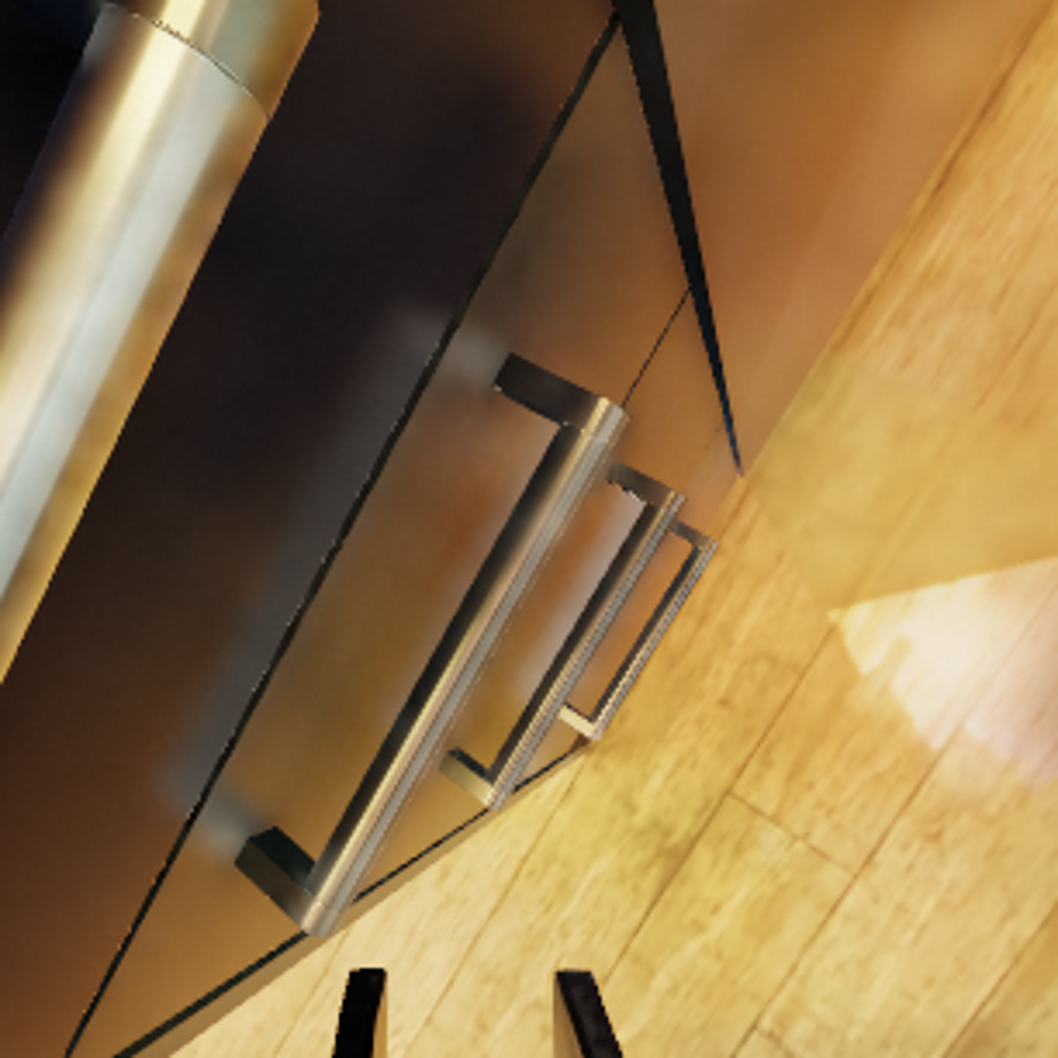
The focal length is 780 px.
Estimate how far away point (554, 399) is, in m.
0.20
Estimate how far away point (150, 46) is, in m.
0.06
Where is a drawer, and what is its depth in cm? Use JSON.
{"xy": [503, 475], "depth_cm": 25.5}
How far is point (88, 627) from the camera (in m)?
0.14
